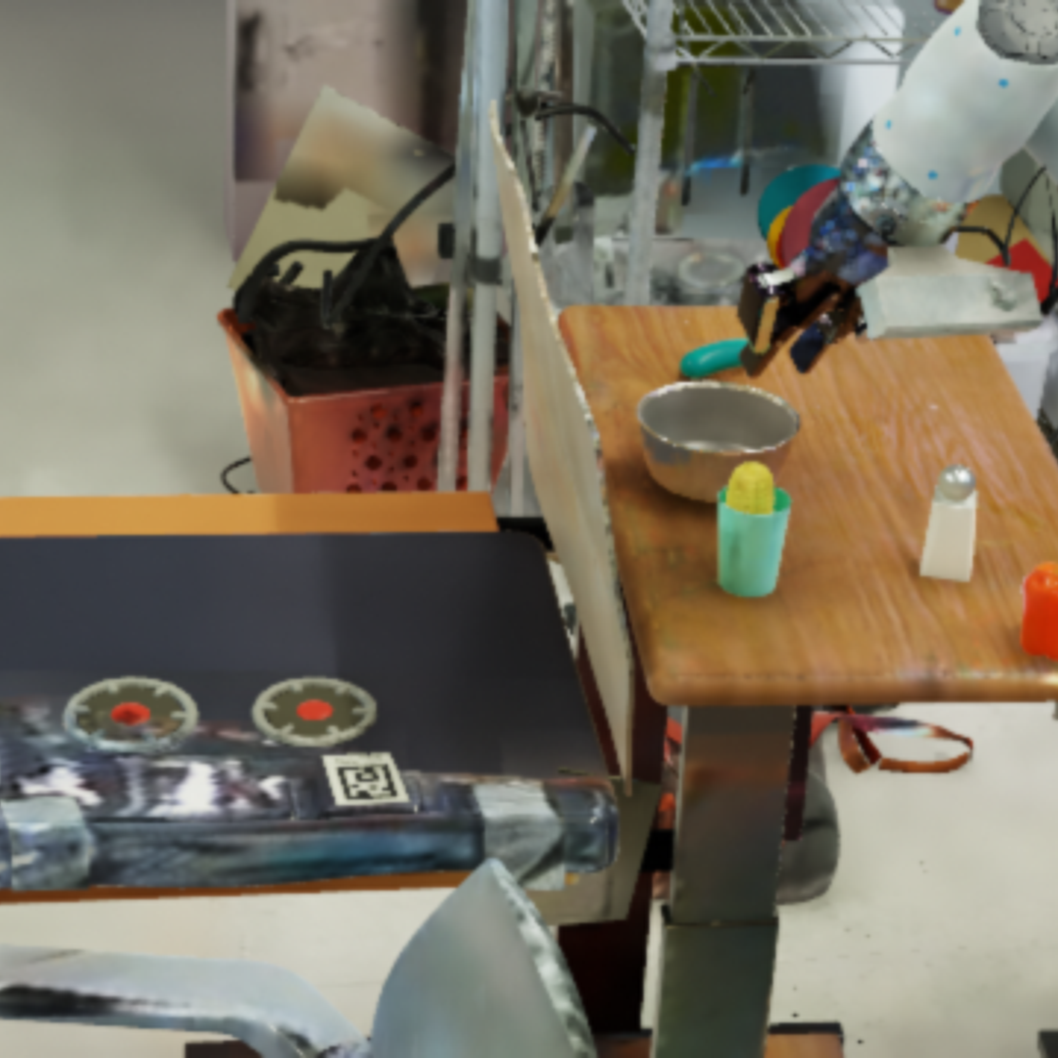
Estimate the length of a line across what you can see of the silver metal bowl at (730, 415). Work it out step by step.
Actual size ≈ 10.9 cm
Edge pixels: (640, 442), (792, 442)
Size in the image = 792 − 640 = 152 px
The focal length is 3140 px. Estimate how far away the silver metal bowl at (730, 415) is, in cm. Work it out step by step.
Distance = focal length × actual size / size in the image = 3140 × 10.9 / 152 = 225.2 cm
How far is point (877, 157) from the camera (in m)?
2.003
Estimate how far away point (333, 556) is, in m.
2.338
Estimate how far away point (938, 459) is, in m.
2.346
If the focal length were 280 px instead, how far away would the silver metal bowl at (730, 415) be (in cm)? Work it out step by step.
Distance = focal length × actual size / size in the image = 280 × 10.9 / 152 = 20.1 cm
